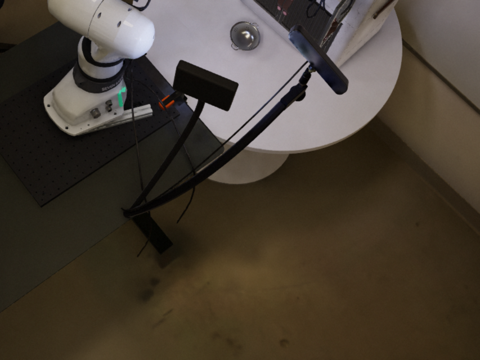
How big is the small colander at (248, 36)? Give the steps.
True size ≈ 10.0 cm
Endpoints: (230, 36), (260, 36)
Size in pixels = 260 - 230 = 30 px
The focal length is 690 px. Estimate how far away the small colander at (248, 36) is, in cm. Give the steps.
Depth = focal length · true size / size in pixels = 690 · 10.0 / 30 = 230.0 cm
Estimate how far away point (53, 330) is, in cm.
252.3
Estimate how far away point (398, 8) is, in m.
2.434
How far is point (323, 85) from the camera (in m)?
2.214
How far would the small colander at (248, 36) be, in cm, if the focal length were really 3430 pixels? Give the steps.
Depth = focal length · true size / size in pixels = 3430 · 10.0 / 30 = 1143.3 cm
